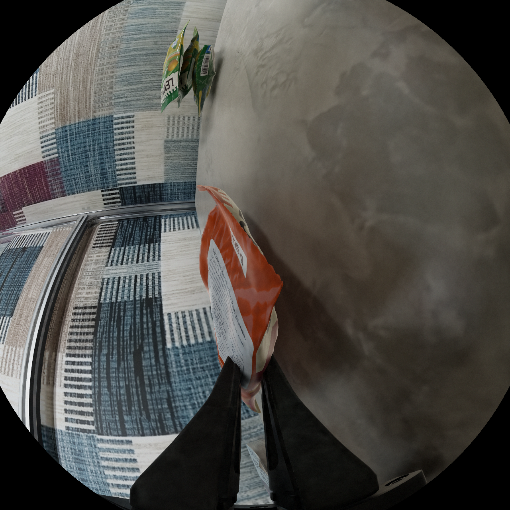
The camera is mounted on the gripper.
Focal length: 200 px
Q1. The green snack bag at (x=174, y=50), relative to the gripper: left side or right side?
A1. left

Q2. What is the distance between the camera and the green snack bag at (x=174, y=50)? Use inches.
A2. 6.6

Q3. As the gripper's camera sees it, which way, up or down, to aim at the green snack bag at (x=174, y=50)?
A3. up

